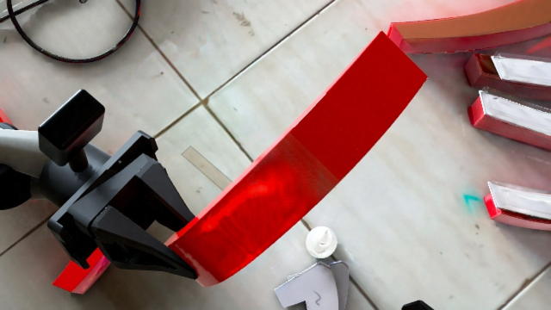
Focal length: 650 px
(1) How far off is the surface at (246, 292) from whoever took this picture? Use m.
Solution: ~0.713 meters
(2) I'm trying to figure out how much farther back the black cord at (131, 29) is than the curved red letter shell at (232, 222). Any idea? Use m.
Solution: ~0.380 meters
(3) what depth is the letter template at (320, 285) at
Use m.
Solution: ~0.707 meters
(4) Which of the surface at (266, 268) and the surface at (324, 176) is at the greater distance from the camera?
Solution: the surface at (266, 268)
